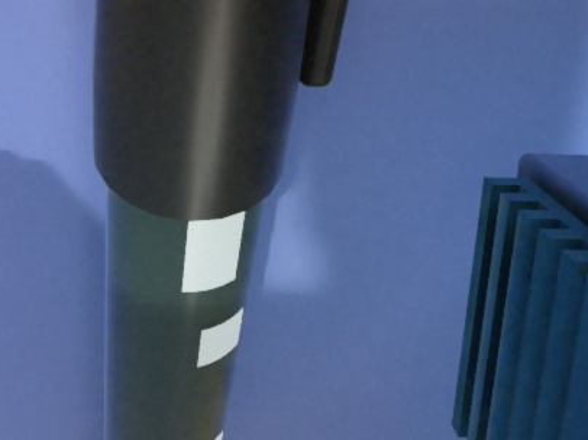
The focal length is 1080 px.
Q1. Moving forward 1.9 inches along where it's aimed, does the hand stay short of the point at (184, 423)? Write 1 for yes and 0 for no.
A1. 0

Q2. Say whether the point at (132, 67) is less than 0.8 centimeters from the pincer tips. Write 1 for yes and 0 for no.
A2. 0

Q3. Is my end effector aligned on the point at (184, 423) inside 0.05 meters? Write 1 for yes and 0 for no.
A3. 1

